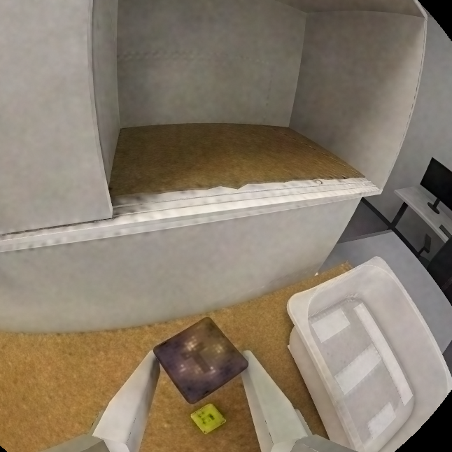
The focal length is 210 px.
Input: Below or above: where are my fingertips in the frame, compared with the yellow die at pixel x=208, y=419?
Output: above
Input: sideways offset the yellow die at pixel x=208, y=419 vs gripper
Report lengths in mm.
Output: right: 11 millimeters
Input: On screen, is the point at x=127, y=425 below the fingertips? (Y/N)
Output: Y
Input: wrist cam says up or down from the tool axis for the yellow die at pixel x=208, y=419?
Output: down
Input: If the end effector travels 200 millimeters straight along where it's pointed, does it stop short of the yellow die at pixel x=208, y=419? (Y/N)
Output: N
